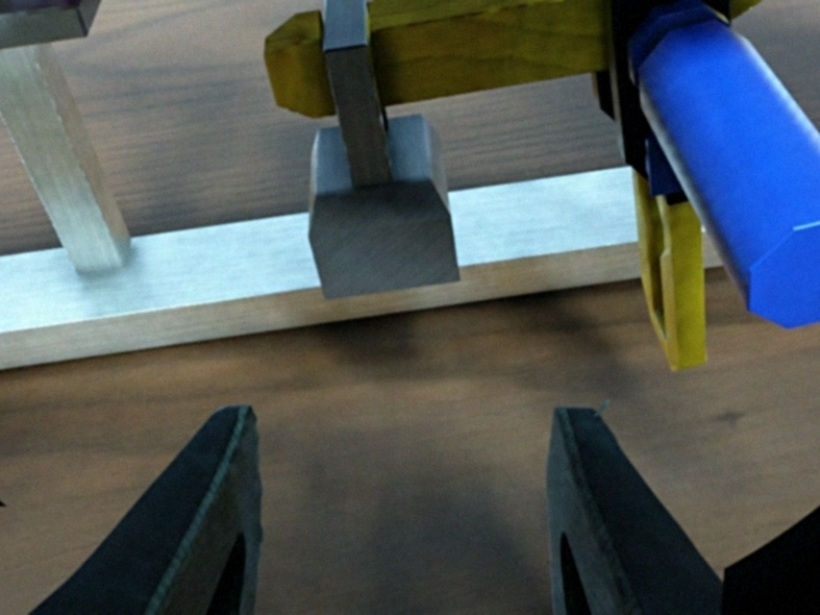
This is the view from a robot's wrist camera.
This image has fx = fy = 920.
end effector approach distance the pin at (749, 131) = 1.0 cm
end effector approach distance the weight at (401, 209) = 3.8 cm
end effector approach distance the spot at pixel (799, 64) = 24.1 cm
end effector approach distance the spot at pixel (62, 130) = 13.2 cm
